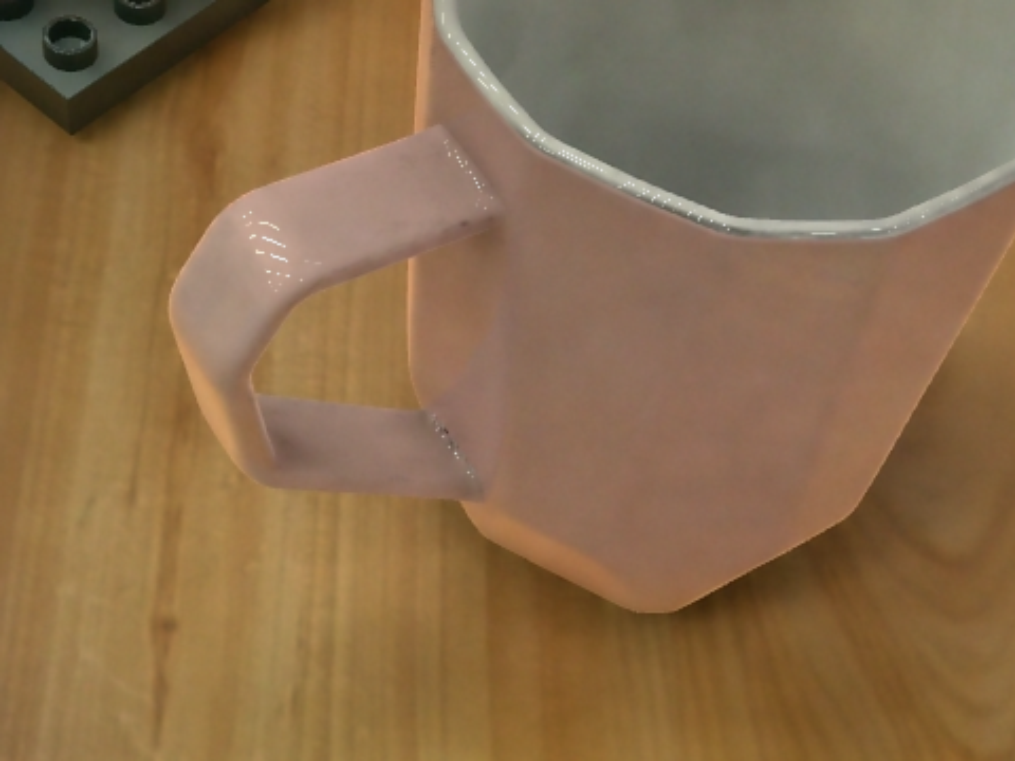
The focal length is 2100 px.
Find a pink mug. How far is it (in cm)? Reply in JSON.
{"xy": [595, 284], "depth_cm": 24.7}
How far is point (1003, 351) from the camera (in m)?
0.373
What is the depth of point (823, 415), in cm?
26.7
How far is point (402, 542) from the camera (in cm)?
33.1
